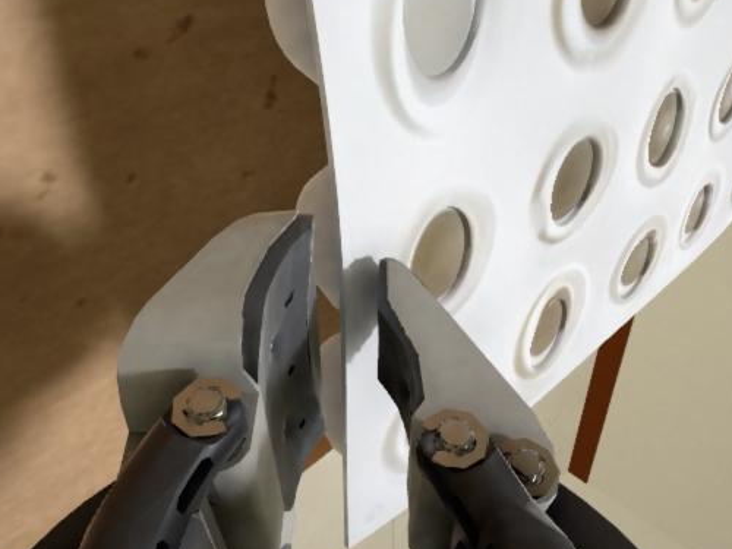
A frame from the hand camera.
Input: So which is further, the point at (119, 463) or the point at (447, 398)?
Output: the point at (119, 463)
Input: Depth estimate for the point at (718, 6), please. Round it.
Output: about 20 cm
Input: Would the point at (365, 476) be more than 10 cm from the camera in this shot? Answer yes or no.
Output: yes
